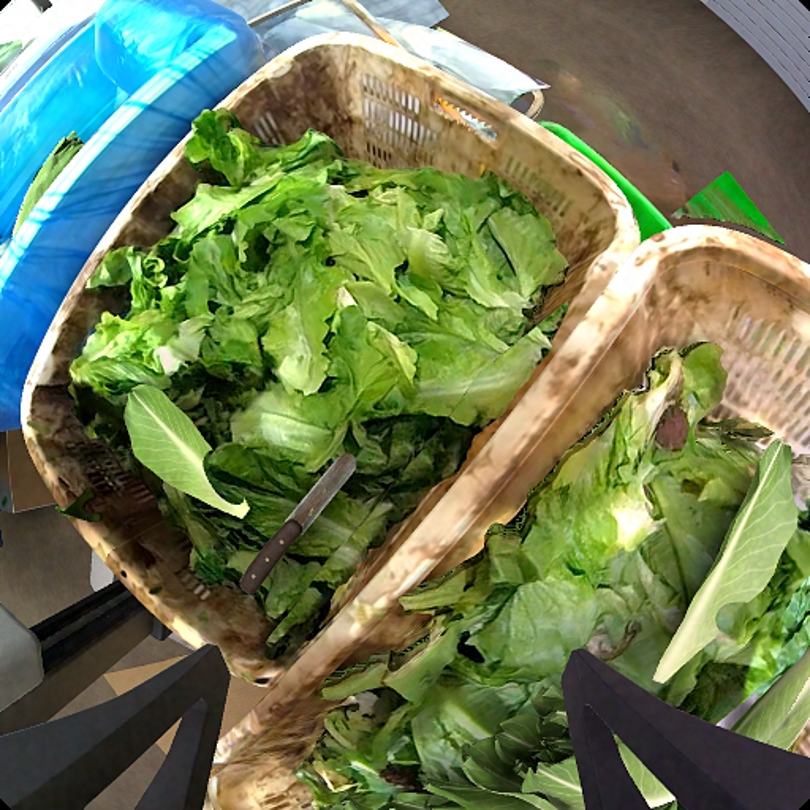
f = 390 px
- The dark handled knife near [309, 511], left of the hand or right of it? Tell me briefly.
- Going by the photo, left.
- tool tip to the spot at [306, 353], distance please
Tell me briefly.
- Around 332mm to the spot at [306, 353].
- what is distance of the dark handled knife near [309, 511] to the camera
Tell me briefly.
- Close to 358mm.
- what's the in-plane offset to the spot at [244, 791] from the tool tip's line
Tell me briefly.
- 169mm to the left and 377mm down should do it.
